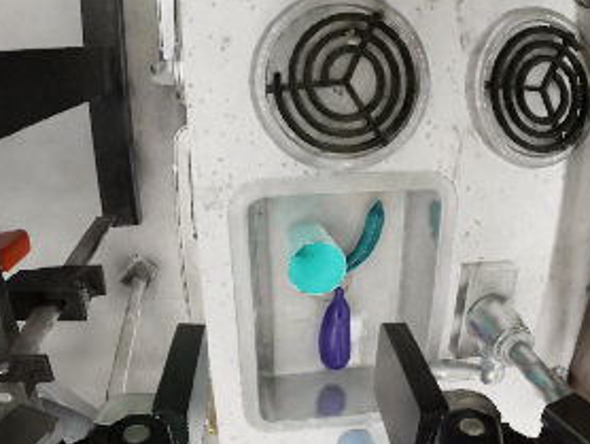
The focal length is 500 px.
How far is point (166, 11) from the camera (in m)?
0.435
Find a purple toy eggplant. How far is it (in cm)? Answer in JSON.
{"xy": [338, 353], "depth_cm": 48.2}
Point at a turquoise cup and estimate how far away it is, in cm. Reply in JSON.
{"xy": [306, 255], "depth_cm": 47.0}
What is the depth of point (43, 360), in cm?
23.1
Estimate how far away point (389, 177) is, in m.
0.378
